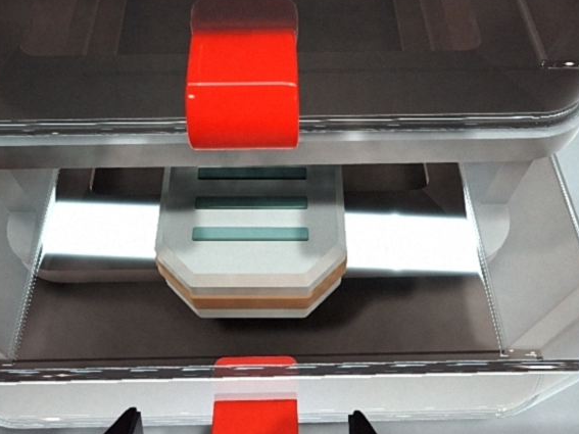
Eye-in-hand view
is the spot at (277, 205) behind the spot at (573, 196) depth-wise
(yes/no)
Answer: No.
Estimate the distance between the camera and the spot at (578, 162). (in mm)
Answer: 174
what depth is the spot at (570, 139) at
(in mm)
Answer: 111
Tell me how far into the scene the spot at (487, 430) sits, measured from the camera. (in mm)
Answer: 134
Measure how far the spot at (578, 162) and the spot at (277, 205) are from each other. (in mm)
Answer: 102
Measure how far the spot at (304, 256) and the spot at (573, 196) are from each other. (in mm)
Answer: 92
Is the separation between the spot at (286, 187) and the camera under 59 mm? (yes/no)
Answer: No.
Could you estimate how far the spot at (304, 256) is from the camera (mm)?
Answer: 122
